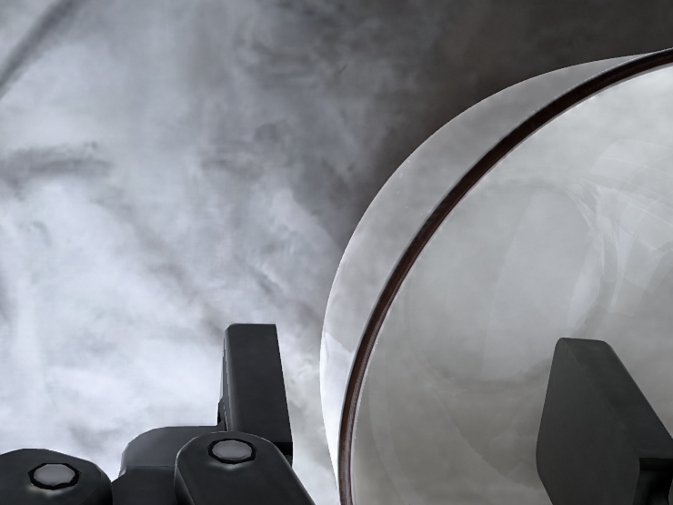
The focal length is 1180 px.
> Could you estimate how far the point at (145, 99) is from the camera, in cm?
20.3 centimetres
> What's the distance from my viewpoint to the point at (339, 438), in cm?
16.7 centimetres
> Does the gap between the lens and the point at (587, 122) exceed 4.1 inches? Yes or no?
yes
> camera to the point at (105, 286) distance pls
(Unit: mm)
211 millimetres
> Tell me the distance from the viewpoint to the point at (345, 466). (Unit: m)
0.168 metres
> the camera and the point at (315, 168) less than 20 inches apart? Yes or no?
yes
